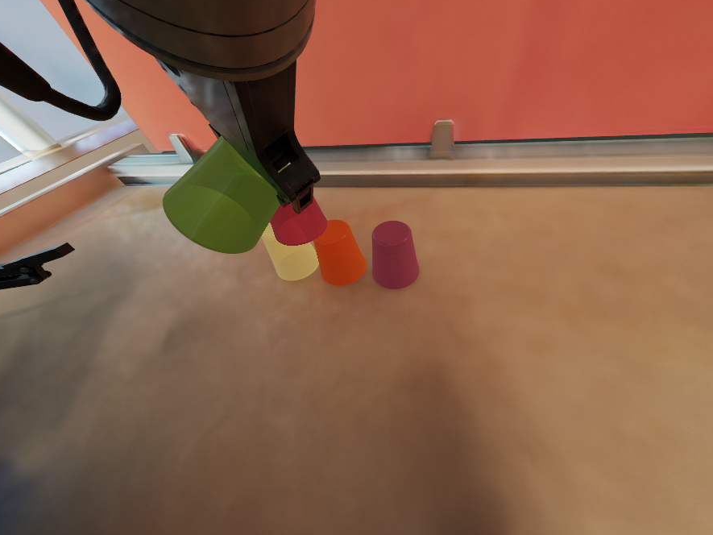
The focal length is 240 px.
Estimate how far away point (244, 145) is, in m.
0.12
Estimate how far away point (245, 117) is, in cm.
8.8
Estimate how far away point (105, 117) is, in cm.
7.2
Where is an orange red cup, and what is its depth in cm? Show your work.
Pixel: (342, 262)
Opposite edges: (325, 229), (350, 283)
Apparent span = √((350 − 325)² + (283 − 229)²) = 60 px
True span ≈ 9.0 cm
Depth = focal length × true span ÷ apparent span = 240 × 9.0 ÷ 60 = 36.0 cm
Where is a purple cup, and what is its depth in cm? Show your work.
Pixel: (394, 257)
Opposite edges: (394, 220), (395, 289)
Apparent span = √((395 − 394)² + (289 − 220)²) = 69 px
True span ≈ 10.0 cm
Depth = focal length × true span ÷ apparent span = 240 × 10.0 ÷ 69 = 34.8 cm
